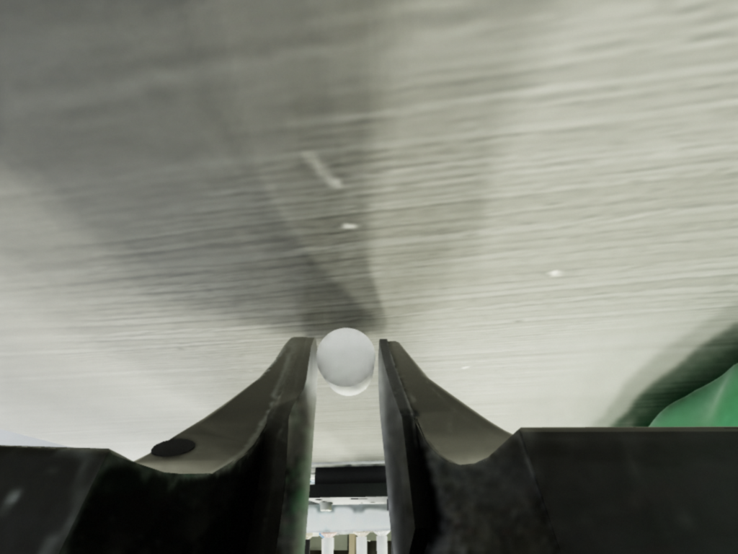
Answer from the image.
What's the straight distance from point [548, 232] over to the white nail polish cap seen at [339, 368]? The Euclidean distance from point [548, 232] to the white nail polish cap seen at [339, 368] measures 2.4 inches.
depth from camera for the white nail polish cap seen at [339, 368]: The white nail polish cap seen at [339, 368] appears at a camera distance of 4.9 inches.
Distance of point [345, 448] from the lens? Point [345, 448] appears at a camera distance of 13.1 inches.
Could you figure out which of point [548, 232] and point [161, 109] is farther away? Of point [548, 232] and point [161, 109], the one farther from the camera is point [548, 232].
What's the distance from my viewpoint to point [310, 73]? The photo places point [310, 73] at a depth of 2.8 inches.
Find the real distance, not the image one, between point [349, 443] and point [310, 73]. The real-world distance between point [349, 443] and point [310, 73] is approximately 11.2 inches.
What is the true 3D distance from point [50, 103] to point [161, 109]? Measured in 3D, the distance from point [50, 103] to point [161, 109] is 0.7 inches.
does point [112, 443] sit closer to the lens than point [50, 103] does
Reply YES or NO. NO
